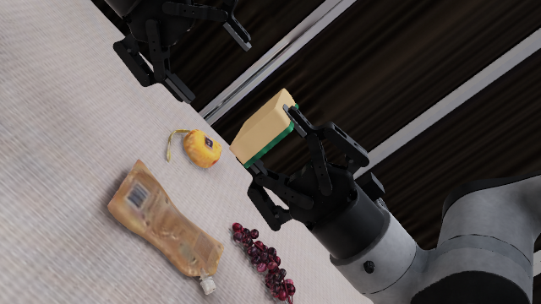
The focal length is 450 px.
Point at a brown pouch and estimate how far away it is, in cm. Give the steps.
Location: (138, 203)
Endpoints: (121, 182), (211, 275)
Size in pixels = sqrt((211 - 121)^2 + (275 - 182)^2) = 129 px
Real size: about 18.0 cm
Distance from the camera = focal length * real size / size in pixels = 450 * 18.0 / 129 = 62.8 cm
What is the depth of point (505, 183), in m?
0.508
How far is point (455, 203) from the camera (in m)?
0.528
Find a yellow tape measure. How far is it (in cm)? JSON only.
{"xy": [211, 150], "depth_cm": 83.4}
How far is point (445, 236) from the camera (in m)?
0.495
